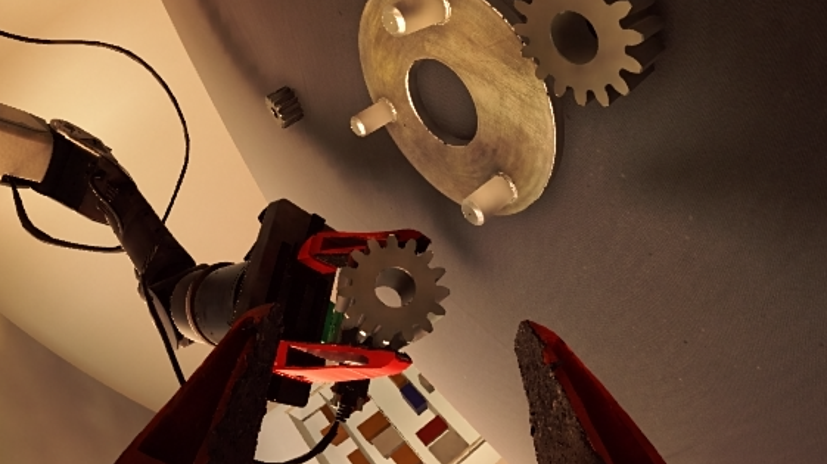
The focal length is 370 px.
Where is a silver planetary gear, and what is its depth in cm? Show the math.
Position in the image: (398, 324)
Endpoints: (337, 281), (439, 302)
Apparent size = sqrt((439 - 337)^2 + (302 - 281)^2) = 104 px
Actual size ≈ 4.0 cm
Distance = focal length * actual size / apparent size = 370 * 4.0 / 104 = 14.2 cm
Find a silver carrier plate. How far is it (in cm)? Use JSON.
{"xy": [491, 171], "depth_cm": 17.6}
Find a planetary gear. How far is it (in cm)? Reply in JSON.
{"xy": [557, 41], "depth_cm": 8.5}
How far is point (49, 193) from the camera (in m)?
0.331
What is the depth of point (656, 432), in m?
0.166
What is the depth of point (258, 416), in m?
0.074
